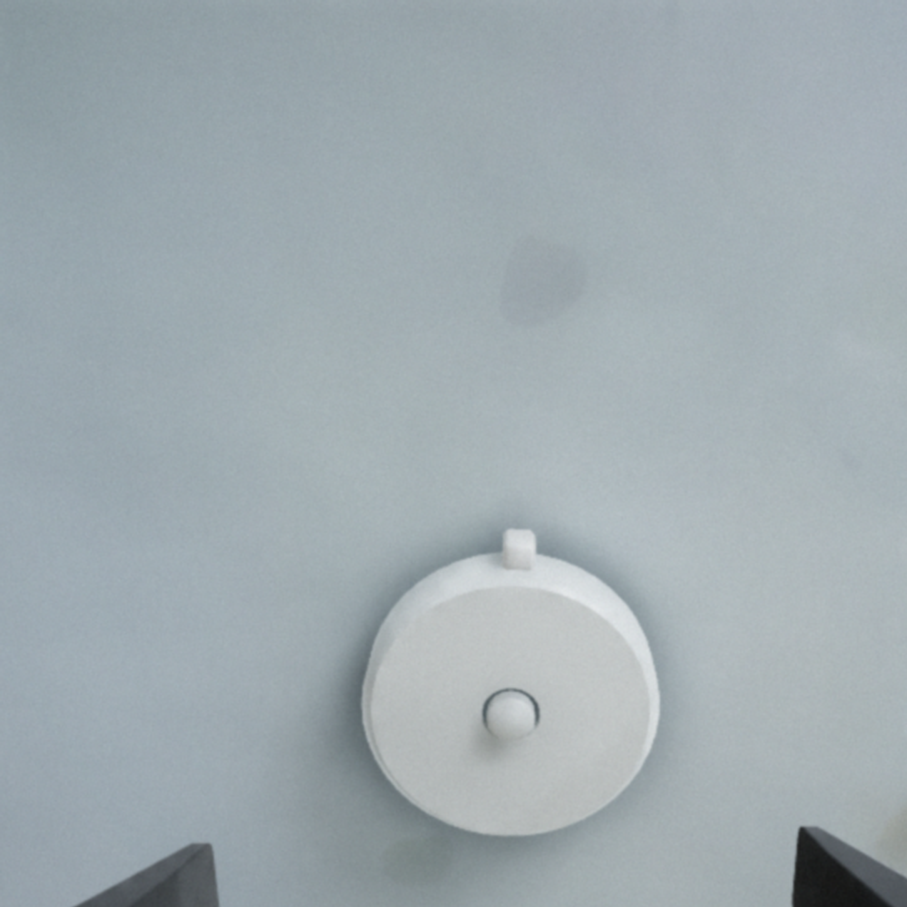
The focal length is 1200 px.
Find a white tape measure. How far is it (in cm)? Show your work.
Position in the image: (443, 675)
Endpoints: (407, 798), (614, 591)
Apparent span = sqrt((614 - 407)^2 + (798 - 591)^2) = 293 px
Actual span: about 5.7 cm
Depth = focal length * actual span / apparent span = 1200 * 5.7 / 293 = 23.3 cm
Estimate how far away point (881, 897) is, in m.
0.14
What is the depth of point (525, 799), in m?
0.23
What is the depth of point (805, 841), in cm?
16.6
